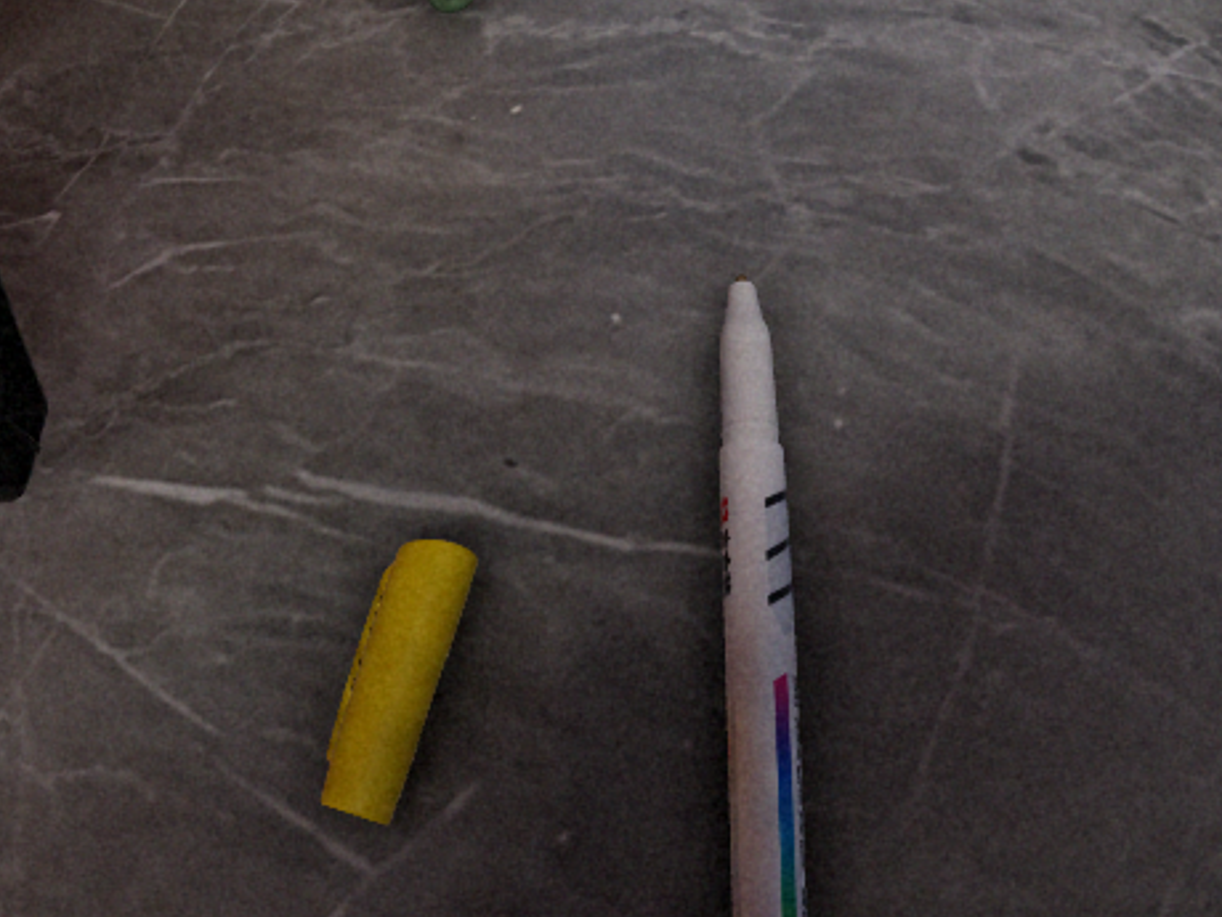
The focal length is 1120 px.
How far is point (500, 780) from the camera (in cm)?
16.3
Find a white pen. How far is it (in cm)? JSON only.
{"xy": [777, 742], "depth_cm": 15.1}
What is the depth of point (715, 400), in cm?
17.7
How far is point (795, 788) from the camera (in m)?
0.151
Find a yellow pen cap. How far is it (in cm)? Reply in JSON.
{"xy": [365, 777], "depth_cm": 15.2}
